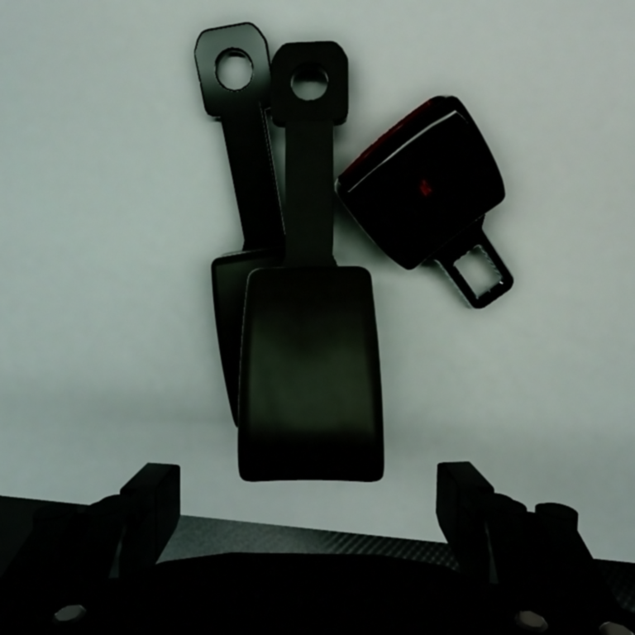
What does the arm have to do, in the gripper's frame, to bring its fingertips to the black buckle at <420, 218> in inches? Right by 1.6 inches / up by 3.2 inches / forward by 1.9 inches
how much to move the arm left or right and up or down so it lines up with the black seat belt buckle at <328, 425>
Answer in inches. Right by 0.2 inches / up by 0.4 inches
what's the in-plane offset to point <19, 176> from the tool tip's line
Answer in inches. Left by 4.9 inches / up by 4.0 inches
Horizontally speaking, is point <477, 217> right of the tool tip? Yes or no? Yes
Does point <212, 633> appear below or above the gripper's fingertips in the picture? Below
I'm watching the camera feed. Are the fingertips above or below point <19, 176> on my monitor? Below
